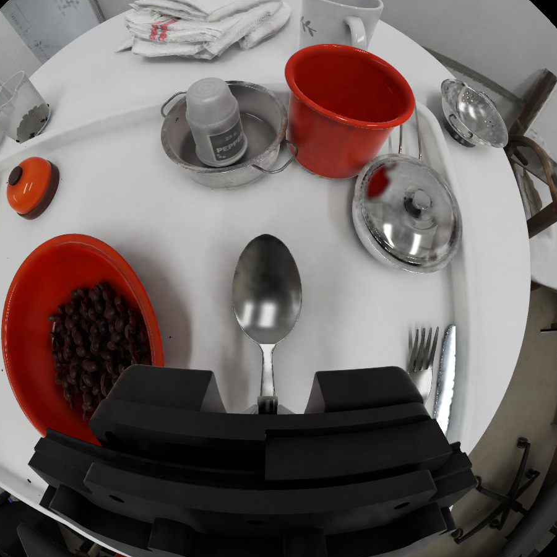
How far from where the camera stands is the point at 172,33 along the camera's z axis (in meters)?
0.191

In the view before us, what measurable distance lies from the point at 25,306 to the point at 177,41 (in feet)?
1.025

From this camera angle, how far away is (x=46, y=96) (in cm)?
22.8

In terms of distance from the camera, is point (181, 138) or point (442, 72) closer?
point (181, 138)

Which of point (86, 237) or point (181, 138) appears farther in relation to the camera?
point (181, 138)

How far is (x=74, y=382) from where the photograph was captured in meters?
0.156

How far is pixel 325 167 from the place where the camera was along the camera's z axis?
19.0 centimetres

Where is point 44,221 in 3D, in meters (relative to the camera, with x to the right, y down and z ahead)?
(-0.245, -0.062, 0.196)

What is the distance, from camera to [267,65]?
9.25 inches

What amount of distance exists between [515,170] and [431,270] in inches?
36.68

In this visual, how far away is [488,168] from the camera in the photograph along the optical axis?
230 millimetres

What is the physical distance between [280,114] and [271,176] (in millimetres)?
52

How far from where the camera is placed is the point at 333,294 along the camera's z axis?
0.648 ft

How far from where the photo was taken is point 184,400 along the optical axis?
4.0cm

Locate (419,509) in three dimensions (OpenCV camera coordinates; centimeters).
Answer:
(2.3, 3.6, 2.6)

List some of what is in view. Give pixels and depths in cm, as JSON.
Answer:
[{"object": "red mug", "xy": [330, 101], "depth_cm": 20.3}, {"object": "spoon", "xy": [258, 292], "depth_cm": 15.3}, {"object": "small steel pot", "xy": [259, 117], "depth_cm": 21.3}, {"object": "round silver cookware", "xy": [399, 263], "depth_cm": 17.4}, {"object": "steel colander", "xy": [469, 122], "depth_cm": 23.0}]

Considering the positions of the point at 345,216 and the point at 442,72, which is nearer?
the point at 345,216

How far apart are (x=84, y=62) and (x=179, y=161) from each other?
0.363 metres
